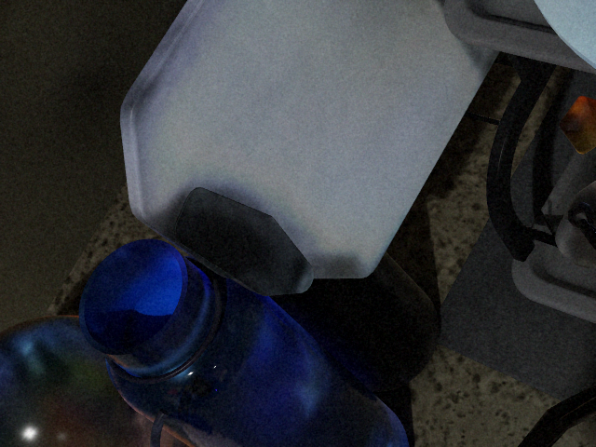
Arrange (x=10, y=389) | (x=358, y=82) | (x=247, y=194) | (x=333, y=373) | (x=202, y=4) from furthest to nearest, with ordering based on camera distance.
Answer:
1. (x=10, y=389)
2. (x=333, y=373)
3. (x=358, y=82)
4. (x=247, y=194)
5. (x=202, y=4)

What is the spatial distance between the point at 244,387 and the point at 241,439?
1.66 inches

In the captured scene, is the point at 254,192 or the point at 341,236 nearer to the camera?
the point at 254,192

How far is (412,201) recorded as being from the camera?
750 millimetres

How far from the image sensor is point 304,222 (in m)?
0.681

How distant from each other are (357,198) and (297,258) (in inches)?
2.07

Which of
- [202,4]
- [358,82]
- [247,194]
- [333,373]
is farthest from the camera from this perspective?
[333,373]

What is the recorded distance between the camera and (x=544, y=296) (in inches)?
30.93

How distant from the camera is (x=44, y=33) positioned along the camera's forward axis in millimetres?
963

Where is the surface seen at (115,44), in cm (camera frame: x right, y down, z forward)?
(-14.3, -14.0, 101.9)

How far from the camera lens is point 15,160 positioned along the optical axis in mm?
975

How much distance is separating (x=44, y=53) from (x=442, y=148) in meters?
0.354

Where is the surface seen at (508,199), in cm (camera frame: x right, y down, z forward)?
(12.4, -1.4, 76.5)

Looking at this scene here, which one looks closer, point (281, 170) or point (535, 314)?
point (281, 170)

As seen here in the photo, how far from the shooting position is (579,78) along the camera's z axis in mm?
916

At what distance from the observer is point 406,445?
826 millimetres

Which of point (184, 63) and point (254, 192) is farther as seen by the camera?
point (254, 192)

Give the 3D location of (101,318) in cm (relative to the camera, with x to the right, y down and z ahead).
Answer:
(-10.1, 4.9, 67.0)

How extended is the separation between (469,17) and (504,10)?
0.020 meters

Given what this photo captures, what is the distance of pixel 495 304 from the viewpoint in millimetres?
860

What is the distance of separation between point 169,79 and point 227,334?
0.143 meters

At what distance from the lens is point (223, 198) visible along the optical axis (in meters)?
0.627

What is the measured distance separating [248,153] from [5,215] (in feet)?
1.318
